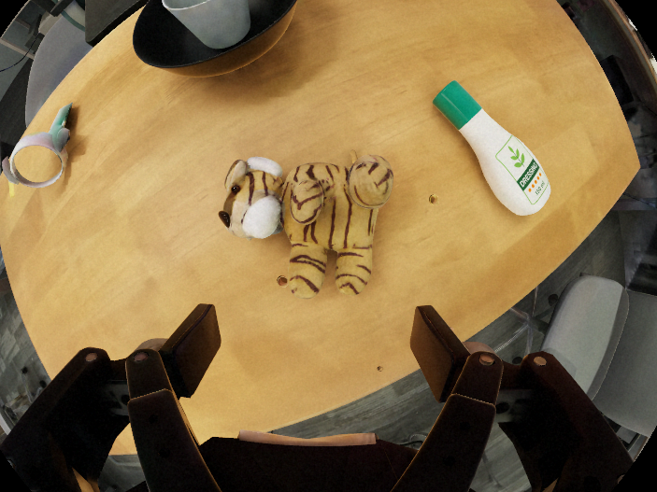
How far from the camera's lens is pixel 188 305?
23.5 centimetres

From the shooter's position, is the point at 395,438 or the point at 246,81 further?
the point at 395,438

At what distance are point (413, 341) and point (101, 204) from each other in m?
0.335

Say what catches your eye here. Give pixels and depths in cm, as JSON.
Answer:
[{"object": "teal white ring", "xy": [61, 133], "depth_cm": 18.2}, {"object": "cup", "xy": [217, 12], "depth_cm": 14.5}, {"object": "white dressing bottle", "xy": [508, 161], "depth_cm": 19.0}, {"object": "tiger plushie", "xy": [313, 214], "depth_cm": 14.2}]

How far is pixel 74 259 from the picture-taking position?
0.227 metres

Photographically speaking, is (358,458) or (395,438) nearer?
(358,458)

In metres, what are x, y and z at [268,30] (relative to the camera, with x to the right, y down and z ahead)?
(-0.045, -0.168, 0.153)

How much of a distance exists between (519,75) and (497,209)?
18.9 centimetres

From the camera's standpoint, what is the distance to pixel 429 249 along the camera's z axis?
0.775ft

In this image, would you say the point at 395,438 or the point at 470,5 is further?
the point at 395,438

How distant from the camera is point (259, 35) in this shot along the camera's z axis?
0.152 metres

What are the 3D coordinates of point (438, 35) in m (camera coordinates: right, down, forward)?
(0.129, -0.241, 0.216)

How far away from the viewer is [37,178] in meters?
0.214

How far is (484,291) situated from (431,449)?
254mm

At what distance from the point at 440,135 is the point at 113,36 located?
0.465 m

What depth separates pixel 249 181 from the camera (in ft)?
0.585

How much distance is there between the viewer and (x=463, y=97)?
0.618 feet

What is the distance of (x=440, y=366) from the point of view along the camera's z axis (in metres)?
0.076
